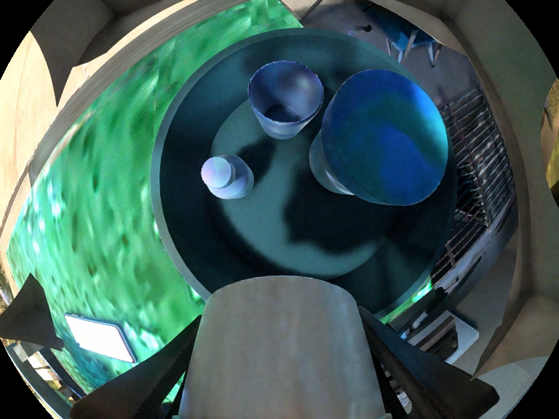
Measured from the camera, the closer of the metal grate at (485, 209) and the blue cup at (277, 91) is the blue cup.
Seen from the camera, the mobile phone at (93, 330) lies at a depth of 8 inches.
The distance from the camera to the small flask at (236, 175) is 6 inches.
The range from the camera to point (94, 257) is 8 inches.
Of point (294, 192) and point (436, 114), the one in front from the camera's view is point (436, 114).
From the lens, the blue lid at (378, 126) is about 4 inches away.
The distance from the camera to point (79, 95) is 14 inches.
